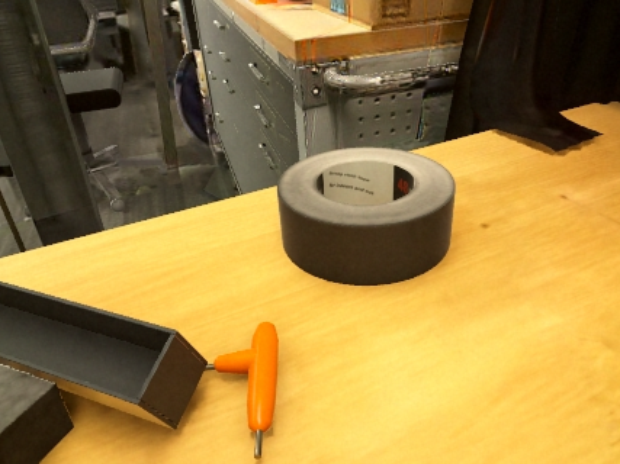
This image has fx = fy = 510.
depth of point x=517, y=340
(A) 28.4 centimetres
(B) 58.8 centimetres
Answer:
A
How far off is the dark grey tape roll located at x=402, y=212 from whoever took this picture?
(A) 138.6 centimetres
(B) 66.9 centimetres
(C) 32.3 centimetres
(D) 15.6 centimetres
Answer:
C
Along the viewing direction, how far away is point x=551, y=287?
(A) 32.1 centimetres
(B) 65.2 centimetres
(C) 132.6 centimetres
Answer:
A
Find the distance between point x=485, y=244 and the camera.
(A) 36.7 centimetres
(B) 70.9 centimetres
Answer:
A
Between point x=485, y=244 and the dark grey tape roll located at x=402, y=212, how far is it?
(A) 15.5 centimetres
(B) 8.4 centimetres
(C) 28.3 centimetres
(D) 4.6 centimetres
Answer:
B
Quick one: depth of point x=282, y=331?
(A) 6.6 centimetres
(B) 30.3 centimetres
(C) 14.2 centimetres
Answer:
B
